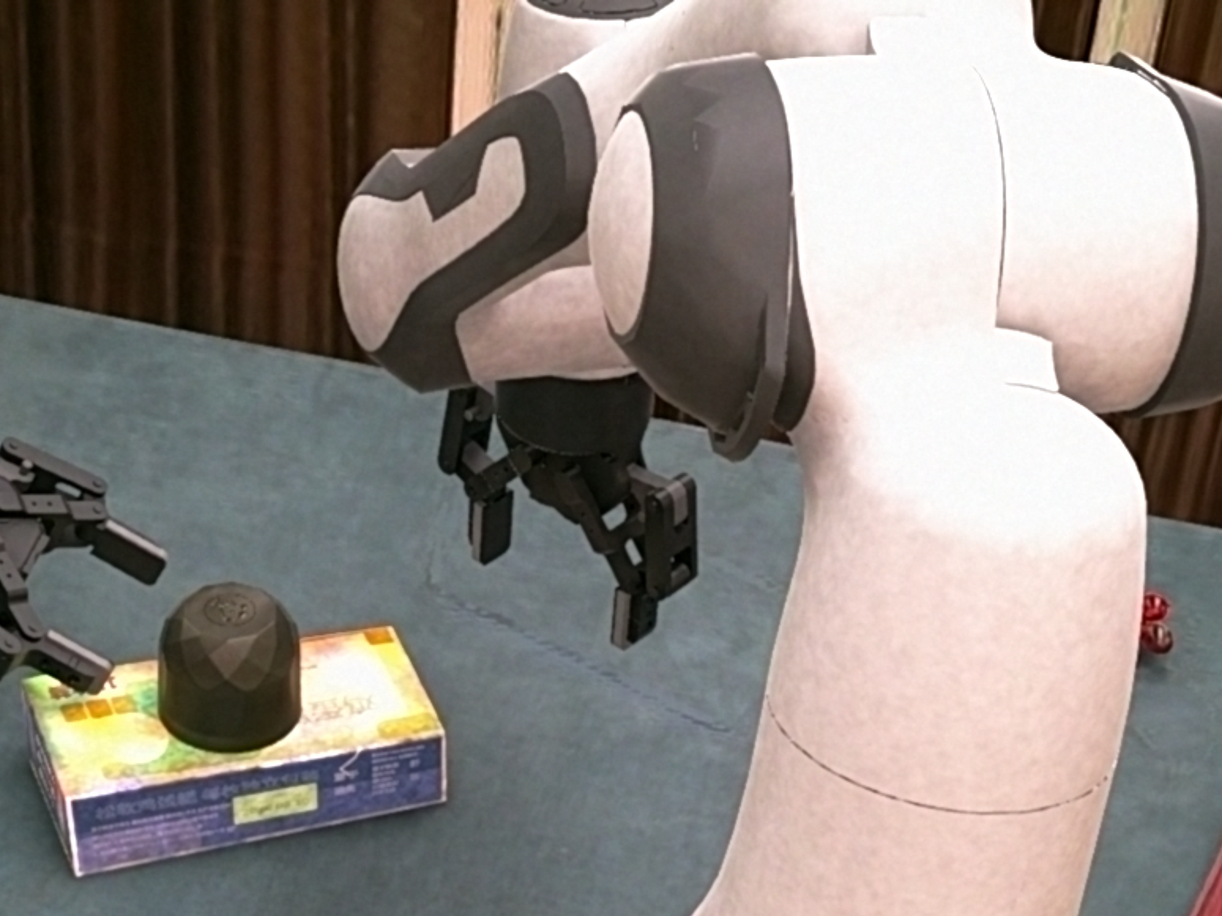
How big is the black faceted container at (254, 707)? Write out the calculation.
Real size: about 8.8 cm
Edge pixels: (230, 582), (230, 753)
Size in the image = 753 - 582 = 171 px
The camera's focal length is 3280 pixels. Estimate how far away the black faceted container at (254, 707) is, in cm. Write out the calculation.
Depth = focal length * real size / size in the image = 3280 * 8.8 / 171 = 168.8 cm
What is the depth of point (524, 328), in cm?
133.9
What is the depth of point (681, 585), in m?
1.56
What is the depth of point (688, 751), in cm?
179.7
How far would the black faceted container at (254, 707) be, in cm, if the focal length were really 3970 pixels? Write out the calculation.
Depth = focal length * real size / size in the image = 3970 * 8.8 / 171 = 204.3 cm
